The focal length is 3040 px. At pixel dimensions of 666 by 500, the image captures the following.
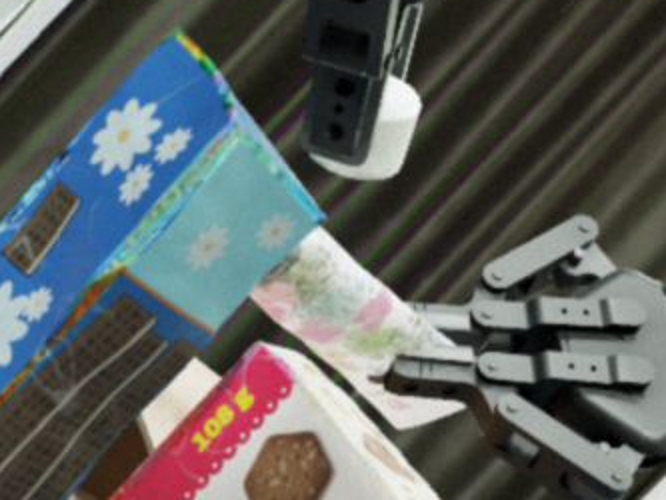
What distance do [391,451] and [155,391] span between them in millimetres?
121

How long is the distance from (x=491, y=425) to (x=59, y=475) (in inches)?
14.50

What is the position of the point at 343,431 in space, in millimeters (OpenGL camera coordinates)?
(3, -53, -901)

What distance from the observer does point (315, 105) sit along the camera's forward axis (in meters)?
0.933

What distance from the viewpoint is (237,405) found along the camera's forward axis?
92.4cm

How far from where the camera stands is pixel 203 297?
80.8 centimetres

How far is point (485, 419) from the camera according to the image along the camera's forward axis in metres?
1.166

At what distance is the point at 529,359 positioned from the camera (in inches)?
46.11

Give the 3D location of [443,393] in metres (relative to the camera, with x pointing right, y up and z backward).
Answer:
(0.042, -0.055, -1.170)

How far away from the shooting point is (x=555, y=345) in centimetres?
118.6

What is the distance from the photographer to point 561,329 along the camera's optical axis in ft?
3.876

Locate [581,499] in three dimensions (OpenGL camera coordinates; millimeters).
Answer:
(95, -95, -1162)

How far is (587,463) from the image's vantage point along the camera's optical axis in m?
1.151

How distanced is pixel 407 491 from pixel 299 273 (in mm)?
220

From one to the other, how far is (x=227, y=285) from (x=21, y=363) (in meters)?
0.059

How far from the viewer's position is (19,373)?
794 mm
